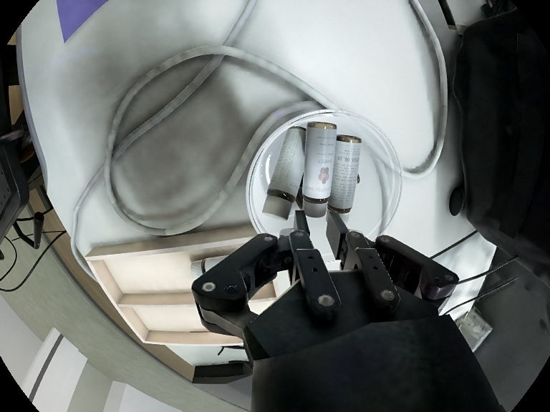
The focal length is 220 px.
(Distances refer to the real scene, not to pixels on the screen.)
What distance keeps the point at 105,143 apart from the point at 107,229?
0.11m

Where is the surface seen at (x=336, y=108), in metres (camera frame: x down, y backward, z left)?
(-0.081, -0.161, -0.050)

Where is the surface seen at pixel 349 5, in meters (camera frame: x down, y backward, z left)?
(-0.198, -0.138, -0.073)

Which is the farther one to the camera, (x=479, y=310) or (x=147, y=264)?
(x=479, y=310)

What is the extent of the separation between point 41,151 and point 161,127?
215mm

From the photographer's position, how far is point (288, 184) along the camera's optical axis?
161 mm

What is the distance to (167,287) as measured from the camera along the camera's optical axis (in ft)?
0.84

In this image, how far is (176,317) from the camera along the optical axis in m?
0.28

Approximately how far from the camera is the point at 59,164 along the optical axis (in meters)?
0.18

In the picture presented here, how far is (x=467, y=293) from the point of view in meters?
0.36

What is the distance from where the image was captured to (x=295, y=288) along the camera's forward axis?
8.7 centimetres

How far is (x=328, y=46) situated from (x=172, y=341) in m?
0.44

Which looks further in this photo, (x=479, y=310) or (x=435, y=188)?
(x=479, y=310)

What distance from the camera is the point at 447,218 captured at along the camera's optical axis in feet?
0.82

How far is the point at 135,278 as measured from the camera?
9.79 inches

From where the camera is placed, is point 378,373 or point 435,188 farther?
point 435,188

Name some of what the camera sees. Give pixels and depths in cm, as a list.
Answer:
- light grey cable (173,106): 16.6 cm
- small bottle (319,137): 14.9 cm

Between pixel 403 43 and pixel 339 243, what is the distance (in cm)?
22.0
